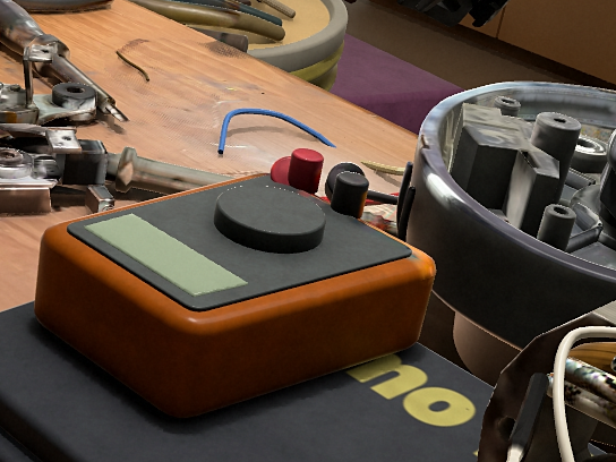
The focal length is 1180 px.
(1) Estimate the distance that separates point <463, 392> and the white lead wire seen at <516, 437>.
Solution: 105 millimeters
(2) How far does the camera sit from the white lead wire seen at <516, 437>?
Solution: 172 millimeters
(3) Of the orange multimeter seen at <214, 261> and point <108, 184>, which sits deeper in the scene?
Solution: point <108, 184>
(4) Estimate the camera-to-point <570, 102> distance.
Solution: 400 millimeters
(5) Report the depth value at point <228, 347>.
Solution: 242 millimeters
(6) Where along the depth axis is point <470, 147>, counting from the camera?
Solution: 332 millimeters
